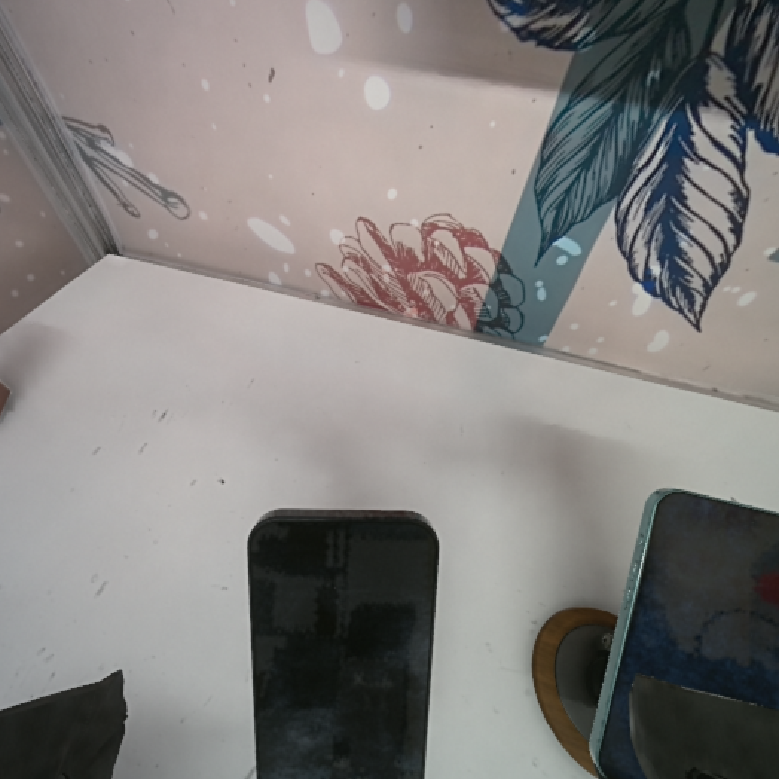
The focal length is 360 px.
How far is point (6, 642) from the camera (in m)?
0.244
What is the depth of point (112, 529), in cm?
28.9
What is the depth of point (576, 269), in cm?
38.5
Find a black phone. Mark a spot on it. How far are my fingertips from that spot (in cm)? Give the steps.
Where the fingertips would meet: pixel (376, 717), depth ≈ 6.8 cm
Black phone: pixel (363, 582), depth ≈ 13.7 cm
Forward = object depth - fingertip depth = 13.7 - 6.8 = 6.9 cm
Right of the fingertips ≈ -0.2 cm
Down from the fingertips ≈ 0.7 cm
Straight-line distance = √(forward² + right² + down²) = √(6.9² + (-0.2)² + 0.7²) = 6.9 cm
